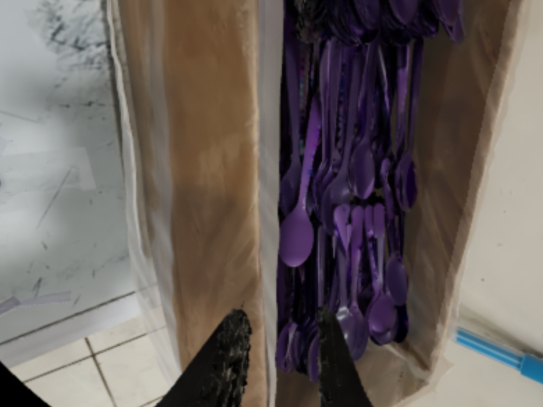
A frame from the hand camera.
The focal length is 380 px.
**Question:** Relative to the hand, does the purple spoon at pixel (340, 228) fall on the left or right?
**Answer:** right

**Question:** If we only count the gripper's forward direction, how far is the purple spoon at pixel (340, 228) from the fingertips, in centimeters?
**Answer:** 18.1

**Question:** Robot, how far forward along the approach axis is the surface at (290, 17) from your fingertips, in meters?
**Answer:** 0.226

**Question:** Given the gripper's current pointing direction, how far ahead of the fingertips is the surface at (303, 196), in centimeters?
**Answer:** 19.3

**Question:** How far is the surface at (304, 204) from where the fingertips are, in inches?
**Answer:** 8.4

